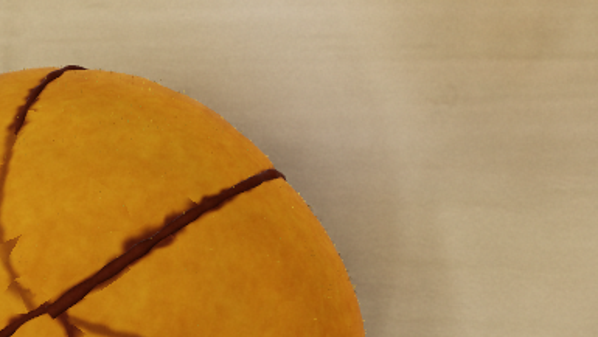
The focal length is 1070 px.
Looking at this photo, what's the depth of the spot at pixel [58, 190]?
Answer: 210 mm
Looking from the camera, how much further away is the spot at pixel [403, 76] than the spot at pixel [142, 184]?
Answer: 70 mm
I want the one farther from the camera, the spot at pixel [202, 252] or the spot at pixel [333, 14].
Answer: the spot at pixel [333, 14]
How far from the camera would you say the spot at pixel [375, 83] is?
Answer: 286 mm
what is distance of the spot at pixel [316, 241] to the camera
Answer: 241 mm
